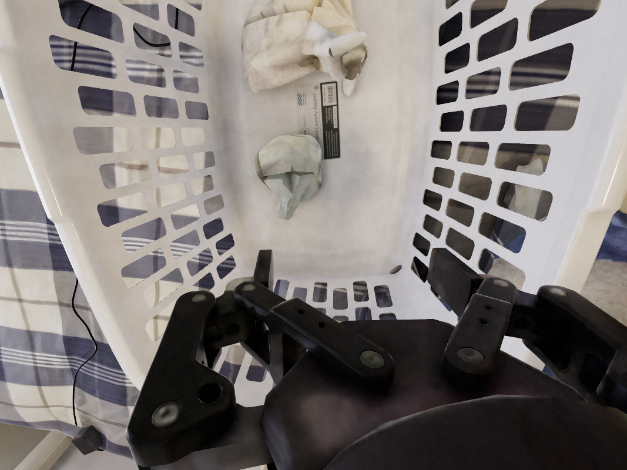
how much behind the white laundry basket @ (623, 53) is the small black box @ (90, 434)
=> 528mm.
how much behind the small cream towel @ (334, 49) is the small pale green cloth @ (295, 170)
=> 111mm.
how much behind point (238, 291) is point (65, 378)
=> 545mm.
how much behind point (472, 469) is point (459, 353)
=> 43mm.
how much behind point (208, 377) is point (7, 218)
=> 447mm.
